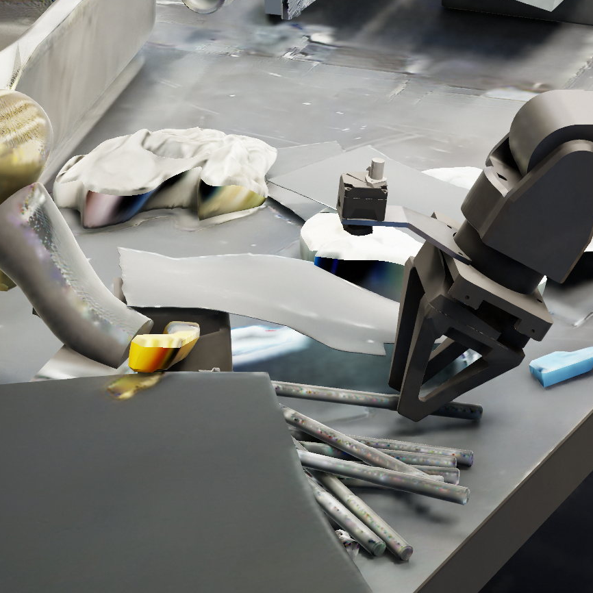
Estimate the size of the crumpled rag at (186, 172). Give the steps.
Real size ≈ 15.5 cm
Edge pixels: (53, 184), (270, 166)
Apparent size = √((270 - 53)² + (184 - 166)²) = 218 px
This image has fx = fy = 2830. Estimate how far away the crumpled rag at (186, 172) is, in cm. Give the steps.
Distance from the camera = focal length · real size / apparent size = 2830 · 15.5 / 218 = 201.2 cm
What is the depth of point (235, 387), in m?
1.638
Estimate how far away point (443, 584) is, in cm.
154.2
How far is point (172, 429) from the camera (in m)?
1.601
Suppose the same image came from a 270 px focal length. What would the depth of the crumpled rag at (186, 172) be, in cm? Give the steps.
Distance from the camera = focal length · real size / apparent size = 270 · 15.5 / 218 = 19.2 cm
